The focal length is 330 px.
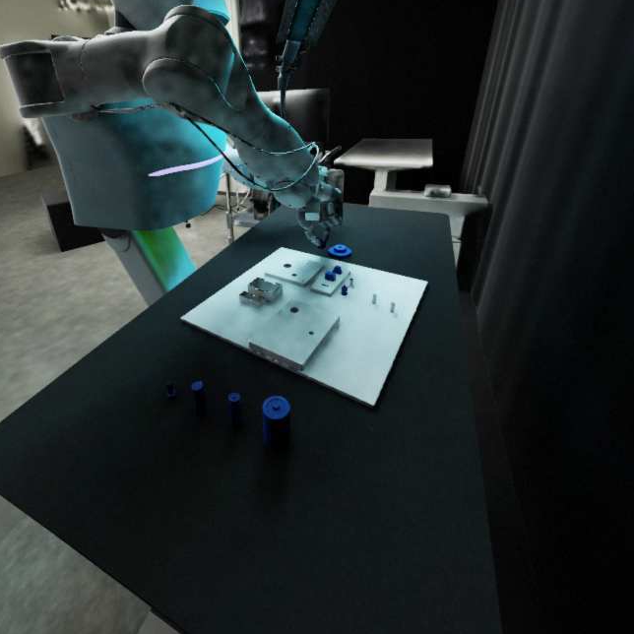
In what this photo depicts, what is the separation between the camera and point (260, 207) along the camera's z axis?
2.15 m

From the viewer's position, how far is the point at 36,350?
1574 mm

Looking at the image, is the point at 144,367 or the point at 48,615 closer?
the point at 144,367

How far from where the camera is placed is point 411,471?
45.6cm

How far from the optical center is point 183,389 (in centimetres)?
51.6

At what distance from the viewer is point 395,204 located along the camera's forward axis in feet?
6.55

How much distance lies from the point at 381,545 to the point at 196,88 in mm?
545

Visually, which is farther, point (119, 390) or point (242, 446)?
point (119, 390)

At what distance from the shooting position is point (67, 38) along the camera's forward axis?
0.41m

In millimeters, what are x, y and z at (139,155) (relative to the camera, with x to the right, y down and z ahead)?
(-340, -313, 536)

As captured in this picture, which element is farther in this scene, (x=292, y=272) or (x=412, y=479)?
(x=292, y=272)

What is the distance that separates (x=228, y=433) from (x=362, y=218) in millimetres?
884

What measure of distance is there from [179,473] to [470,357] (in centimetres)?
157.0

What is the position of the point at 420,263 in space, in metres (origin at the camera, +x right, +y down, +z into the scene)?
(0.251, -0.155, 0.878)

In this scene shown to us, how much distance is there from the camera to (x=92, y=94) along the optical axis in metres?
0.39

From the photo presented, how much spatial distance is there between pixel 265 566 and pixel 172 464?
14.8cm

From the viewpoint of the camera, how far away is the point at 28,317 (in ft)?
5.82
